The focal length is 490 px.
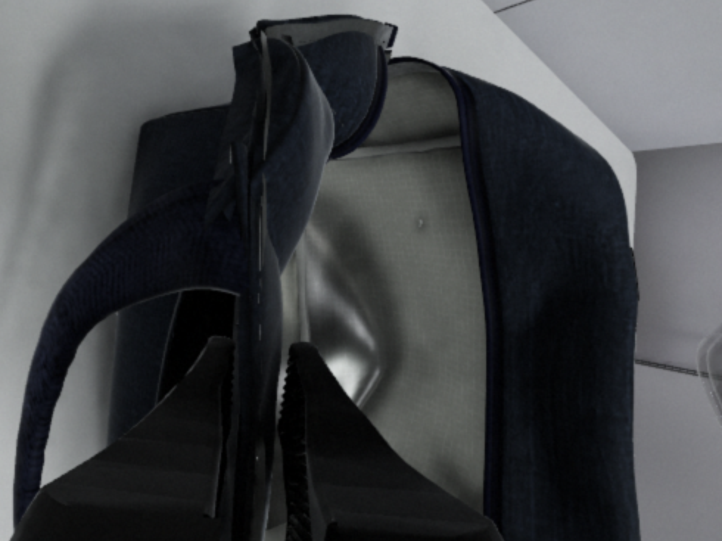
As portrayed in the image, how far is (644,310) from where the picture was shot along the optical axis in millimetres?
762

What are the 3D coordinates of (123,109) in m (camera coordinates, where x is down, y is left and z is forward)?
(-0.080, 0.119, 0.207)

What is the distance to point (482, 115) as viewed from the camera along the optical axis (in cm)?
18.6

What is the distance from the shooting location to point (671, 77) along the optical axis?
0.576 m

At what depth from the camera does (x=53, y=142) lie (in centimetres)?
18.5

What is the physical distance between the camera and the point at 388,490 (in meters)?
0.075

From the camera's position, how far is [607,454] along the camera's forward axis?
206mm

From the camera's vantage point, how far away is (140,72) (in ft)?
0.695

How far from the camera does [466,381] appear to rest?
0.906ft

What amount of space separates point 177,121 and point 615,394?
196 mm

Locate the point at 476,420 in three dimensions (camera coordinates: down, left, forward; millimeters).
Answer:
(66, -47, 272)

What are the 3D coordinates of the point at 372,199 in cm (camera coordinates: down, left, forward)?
(-4.6, 0.1, 28.4)

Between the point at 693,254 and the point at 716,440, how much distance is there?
23.3cm

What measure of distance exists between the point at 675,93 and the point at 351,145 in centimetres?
59.5

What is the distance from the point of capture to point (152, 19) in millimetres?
213
